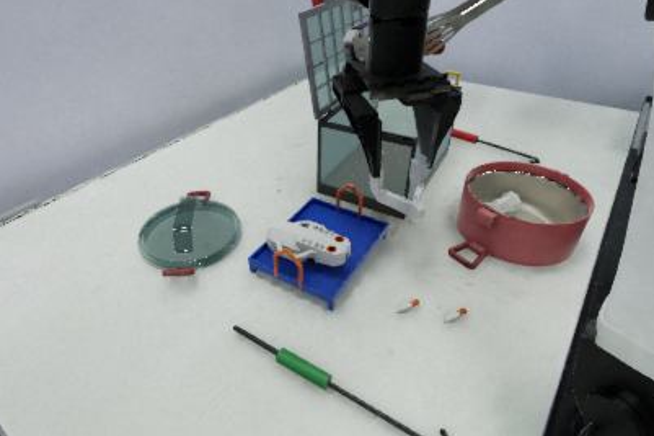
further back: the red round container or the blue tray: the blue tray
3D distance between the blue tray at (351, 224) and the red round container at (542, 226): 22.3 cm
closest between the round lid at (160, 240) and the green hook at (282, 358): the green hook
